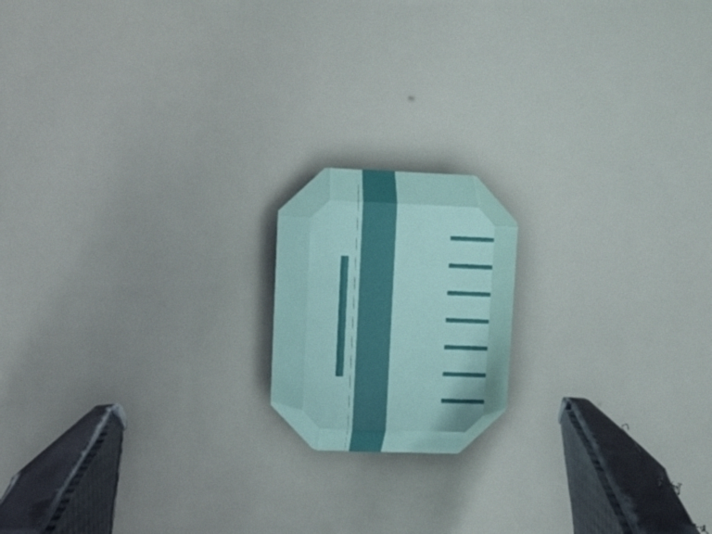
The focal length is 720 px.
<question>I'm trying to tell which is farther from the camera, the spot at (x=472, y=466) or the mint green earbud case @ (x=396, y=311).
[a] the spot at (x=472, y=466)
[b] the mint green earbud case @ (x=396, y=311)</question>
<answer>[a] the spot at (x=472, y=466)</answer>
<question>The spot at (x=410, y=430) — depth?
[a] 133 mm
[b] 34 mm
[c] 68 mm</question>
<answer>[a] 133 mm</answer>
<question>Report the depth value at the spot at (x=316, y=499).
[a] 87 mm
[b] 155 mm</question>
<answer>[b] 155 mm</answer>
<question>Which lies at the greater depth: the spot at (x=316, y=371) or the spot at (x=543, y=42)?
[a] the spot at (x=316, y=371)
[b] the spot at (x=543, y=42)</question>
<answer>[b] the spot at (x=543, y=42)</answer>
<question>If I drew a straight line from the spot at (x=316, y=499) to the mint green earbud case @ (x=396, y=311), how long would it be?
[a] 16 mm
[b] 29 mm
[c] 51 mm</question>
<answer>[c] 51 mm</answer>
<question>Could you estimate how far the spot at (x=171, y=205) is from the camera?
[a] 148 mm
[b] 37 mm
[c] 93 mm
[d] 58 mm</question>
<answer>[a] 148 mm</answer>
